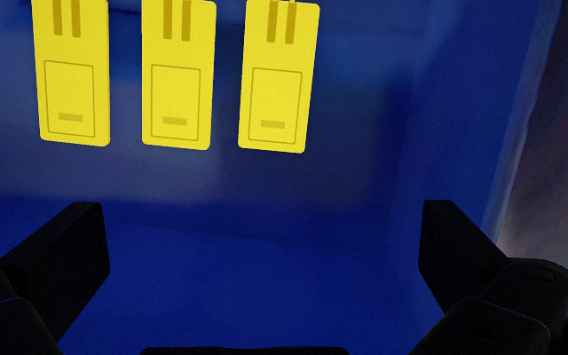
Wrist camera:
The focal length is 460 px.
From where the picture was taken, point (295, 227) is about 50.8 centimeters away.
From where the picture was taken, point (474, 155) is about 29.9 centimeters away.
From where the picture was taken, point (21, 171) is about 49.5 centimeters away.
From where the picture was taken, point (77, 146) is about 48.4 centimeters away.
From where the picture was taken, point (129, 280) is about 41.1 centimeters away.
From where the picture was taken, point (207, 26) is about 42.5 centimeters away.
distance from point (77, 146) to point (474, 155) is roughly 39.0 centimeters
